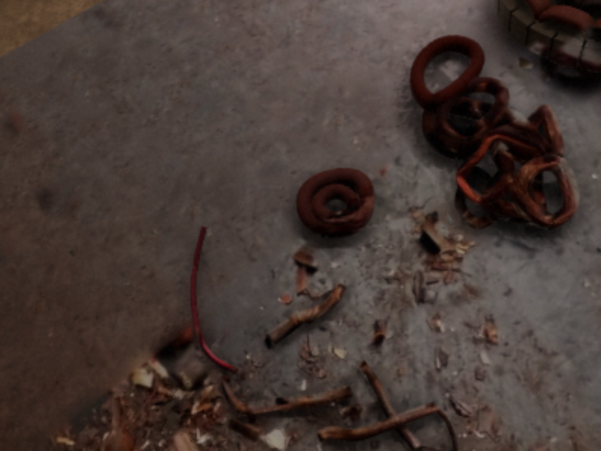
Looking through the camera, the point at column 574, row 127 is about 34.8 centimetres away.
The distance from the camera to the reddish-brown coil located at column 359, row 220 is 31.6 centimetres.
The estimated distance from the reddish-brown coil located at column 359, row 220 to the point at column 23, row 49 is 29.6 centimetres.
